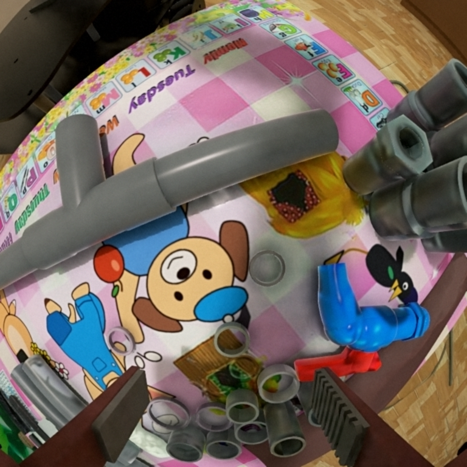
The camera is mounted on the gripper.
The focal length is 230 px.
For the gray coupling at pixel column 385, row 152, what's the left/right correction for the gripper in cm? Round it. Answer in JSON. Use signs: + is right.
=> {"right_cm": 8}
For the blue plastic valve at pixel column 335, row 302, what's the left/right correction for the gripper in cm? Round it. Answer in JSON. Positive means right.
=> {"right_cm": 6}
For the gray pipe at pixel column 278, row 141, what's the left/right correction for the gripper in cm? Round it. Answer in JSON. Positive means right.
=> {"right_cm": 3}
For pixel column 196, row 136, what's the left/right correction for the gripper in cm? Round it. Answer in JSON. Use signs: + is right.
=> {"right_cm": -3}
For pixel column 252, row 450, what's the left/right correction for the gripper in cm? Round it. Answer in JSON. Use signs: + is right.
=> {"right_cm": 2}
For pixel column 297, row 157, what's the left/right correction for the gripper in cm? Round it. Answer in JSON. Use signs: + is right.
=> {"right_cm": 4}
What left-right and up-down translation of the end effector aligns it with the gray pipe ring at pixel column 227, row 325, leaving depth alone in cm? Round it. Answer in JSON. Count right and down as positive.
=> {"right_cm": 0, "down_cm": -1}
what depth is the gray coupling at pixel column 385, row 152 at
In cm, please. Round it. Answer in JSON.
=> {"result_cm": 10}
